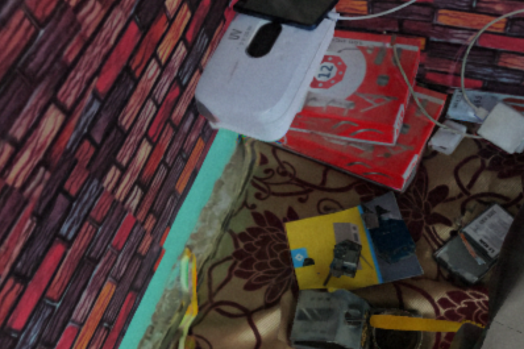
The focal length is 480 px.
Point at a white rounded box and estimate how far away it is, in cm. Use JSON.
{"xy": [263, 90], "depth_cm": 67.0}
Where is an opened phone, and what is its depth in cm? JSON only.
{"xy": [453, 260], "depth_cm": 70.1}
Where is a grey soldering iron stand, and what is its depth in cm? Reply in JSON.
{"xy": [328, 333], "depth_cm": 60.8}
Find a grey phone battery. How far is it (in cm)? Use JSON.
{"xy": [485, 229], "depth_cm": 71.3}
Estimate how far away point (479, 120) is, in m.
0.791
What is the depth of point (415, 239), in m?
0.730
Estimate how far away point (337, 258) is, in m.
0.724
